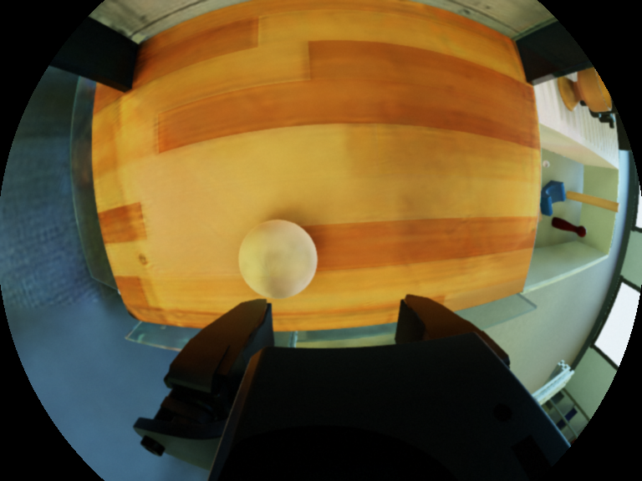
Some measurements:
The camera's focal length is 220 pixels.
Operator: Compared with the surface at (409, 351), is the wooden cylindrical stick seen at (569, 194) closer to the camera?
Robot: No
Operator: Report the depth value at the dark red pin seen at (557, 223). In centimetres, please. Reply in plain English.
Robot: The dark red pin seen at (557, 223) is at a depth of 21.7 centimetres.
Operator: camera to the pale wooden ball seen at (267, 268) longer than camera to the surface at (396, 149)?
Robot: No
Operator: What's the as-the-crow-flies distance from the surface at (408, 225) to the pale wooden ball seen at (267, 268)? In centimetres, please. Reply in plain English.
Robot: The distance of the surface at (408, 225) from the pale wooden ball seen at (267, 268) is about 9.1 centimetres.
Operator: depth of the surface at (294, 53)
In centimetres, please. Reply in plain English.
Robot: In camera coordinates, the surface at (294, 53) has a depth of 10.2 centimetres.
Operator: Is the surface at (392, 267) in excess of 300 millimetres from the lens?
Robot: No
